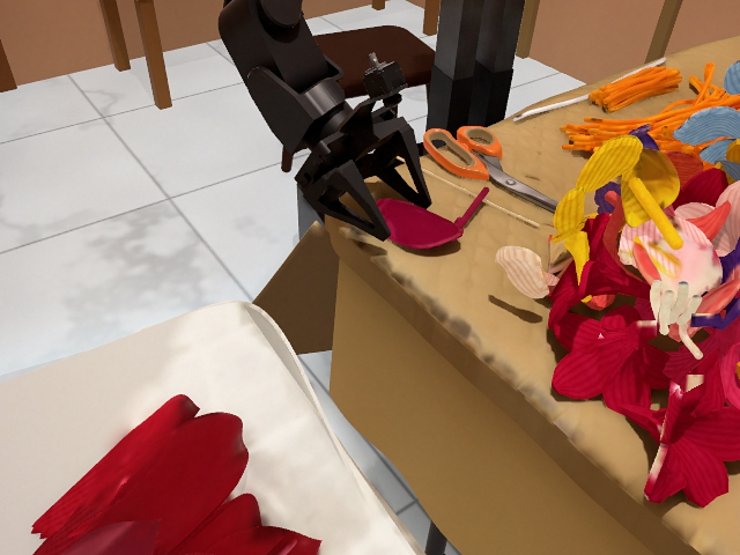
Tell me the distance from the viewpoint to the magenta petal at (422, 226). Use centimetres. The depth is 62.2 cm.
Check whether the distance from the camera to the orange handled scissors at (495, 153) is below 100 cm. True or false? True
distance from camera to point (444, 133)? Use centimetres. Depth: 74.8 cm.
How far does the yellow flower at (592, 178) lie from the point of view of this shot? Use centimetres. That's 52.6 cm.
